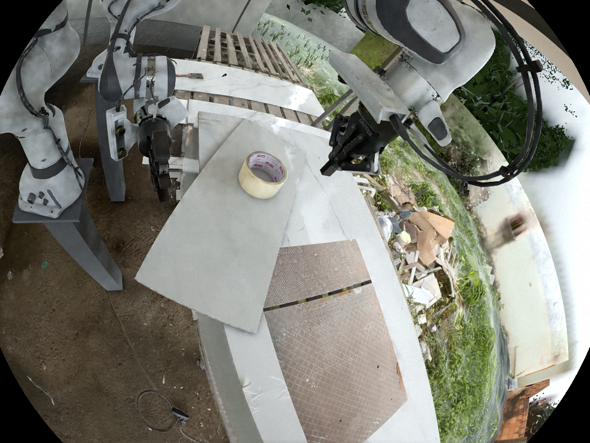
The picture puts the pale yellow tape roll at pixel (253, 183) at a depth of 412 mm.
The picture puts the large white tile at pixel (277, 92) at a depth of 1374 mm.
From where the picture was taken, the light grey rectangular tile at pixel (227, 275) is about 335 mm away.
The Euclidean distance from the large white tile at pixel (277, 92) to the spot at (120, 79) measures 1282 mm.
Between the pale yellow tape roll at pixel (253, 183) and the light grey rectangular tile at pixel (227, 275), the distance is 179 mm.
